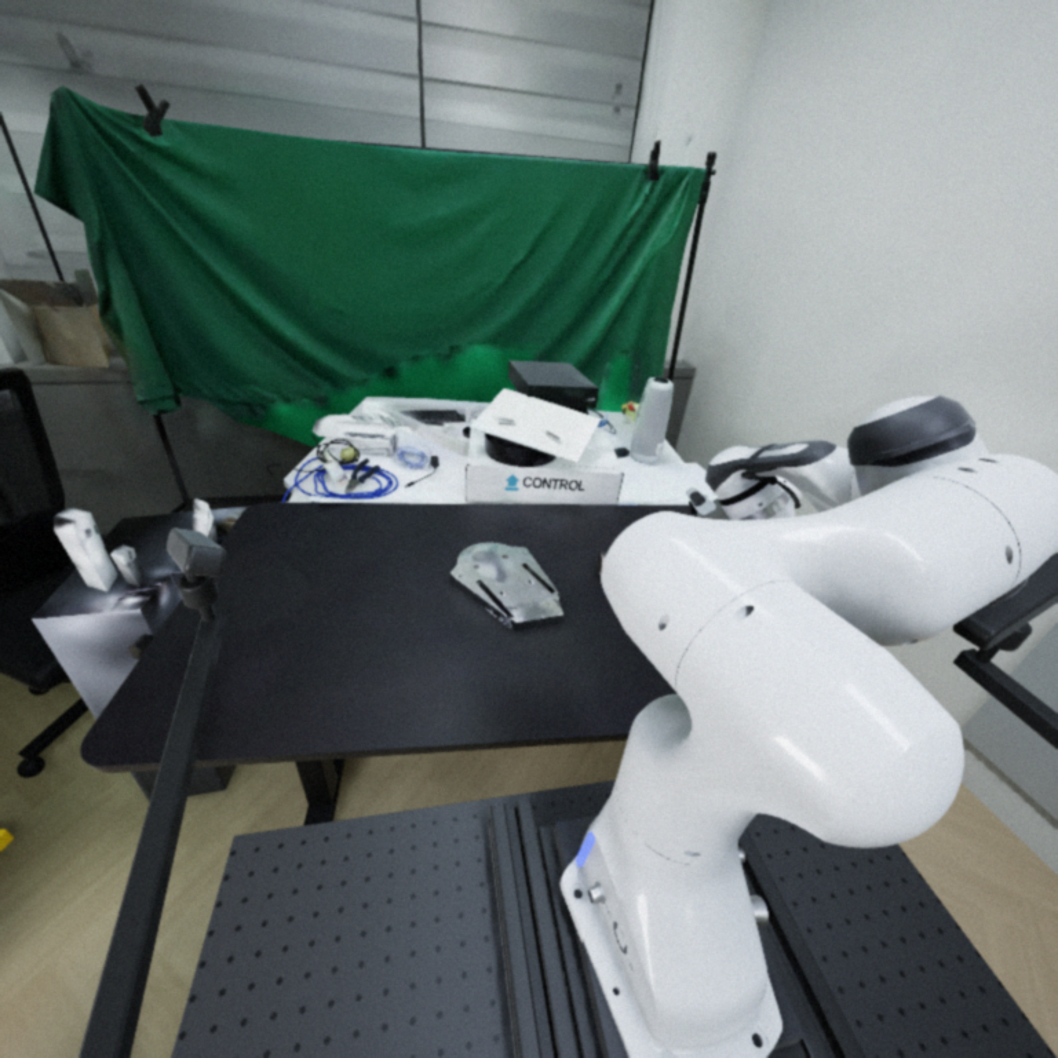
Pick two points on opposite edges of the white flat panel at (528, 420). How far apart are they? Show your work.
Actual size ≈ 29.4 cm
Edges: (487, 407), (587, 441)
Size in pixels = √((587 - 487)² + (441 - 407)²) = 106 px
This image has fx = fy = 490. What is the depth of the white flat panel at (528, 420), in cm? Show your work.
Distance from the camera = focal length · actual size / size in pixels = 490 · 29.4 / 106 = 135.9 cm
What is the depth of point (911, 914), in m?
0.574
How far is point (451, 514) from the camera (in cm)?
125.1
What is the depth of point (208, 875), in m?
1.201
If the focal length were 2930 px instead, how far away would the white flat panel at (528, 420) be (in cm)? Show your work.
Distance from the camera = focal length · actual size / size in pixels = 2930 · 29.4 / 106 = 812.7 cm
